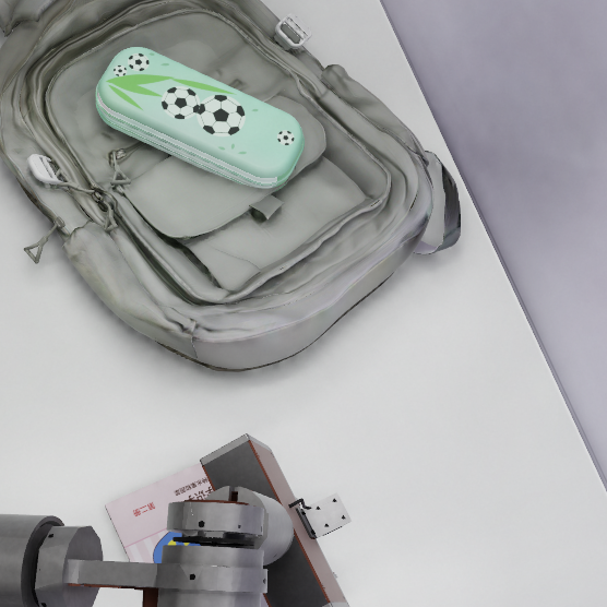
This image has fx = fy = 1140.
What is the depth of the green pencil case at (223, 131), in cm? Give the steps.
Real size: about 20.9 cm
Edge pixels: (102, 75), (295, 164)
Size in the image = sqrt((295 - 102)^2 + (164 - 75)^2) = 213 px
Depth = focal length * real size / size in the image = 1140 * 20.9 / 213 = 111.9 cm
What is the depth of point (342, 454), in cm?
109.0
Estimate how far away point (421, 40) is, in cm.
126.5
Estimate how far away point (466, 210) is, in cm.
123.6
